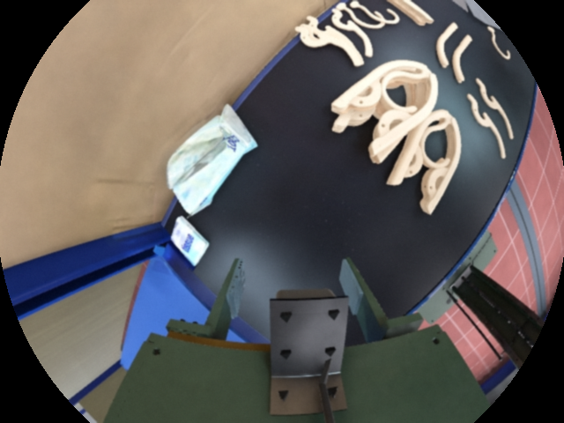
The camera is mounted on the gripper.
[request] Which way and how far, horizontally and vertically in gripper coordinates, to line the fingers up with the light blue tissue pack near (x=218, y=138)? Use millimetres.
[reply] left: 83 / up: 114
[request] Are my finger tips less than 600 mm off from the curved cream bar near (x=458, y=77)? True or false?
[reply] True
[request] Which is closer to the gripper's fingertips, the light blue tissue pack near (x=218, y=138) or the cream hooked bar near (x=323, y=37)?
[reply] light blue tissue pack
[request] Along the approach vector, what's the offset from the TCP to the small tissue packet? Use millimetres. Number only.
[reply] 100
